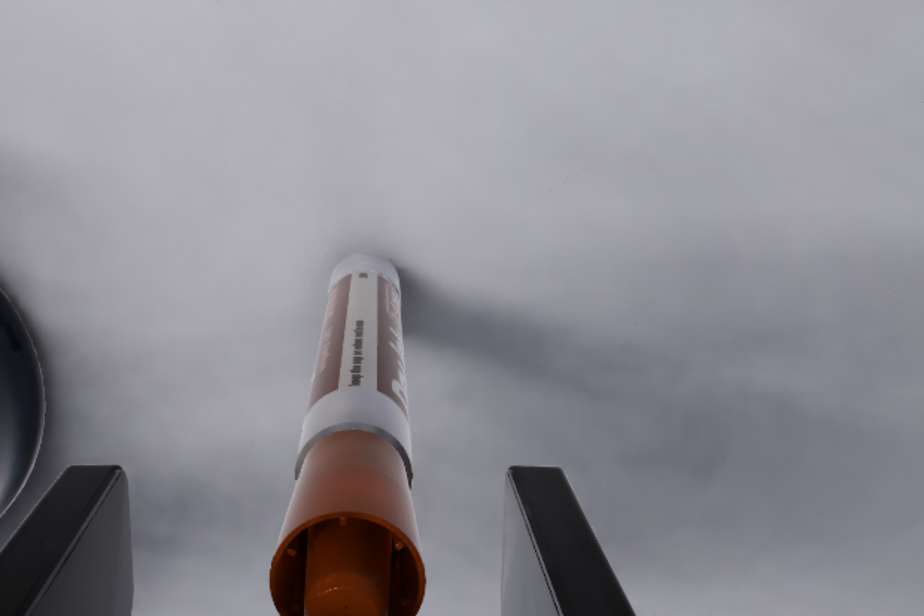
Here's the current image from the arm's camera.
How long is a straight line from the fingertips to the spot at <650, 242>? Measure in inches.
About 5.1 in
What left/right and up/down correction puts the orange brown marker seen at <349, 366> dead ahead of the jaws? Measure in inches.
Right by 0.1 in / up by 0.4 in
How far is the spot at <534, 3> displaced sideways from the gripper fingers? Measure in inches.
Right by 1.8 in
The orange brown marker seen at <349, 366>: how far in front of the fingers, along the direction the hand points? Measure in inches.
About 1.2 in
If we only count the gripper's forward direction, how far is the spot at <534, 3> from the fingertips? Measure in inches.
About 4.0 in
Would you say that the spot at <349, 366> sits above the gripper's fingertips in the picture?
Yes
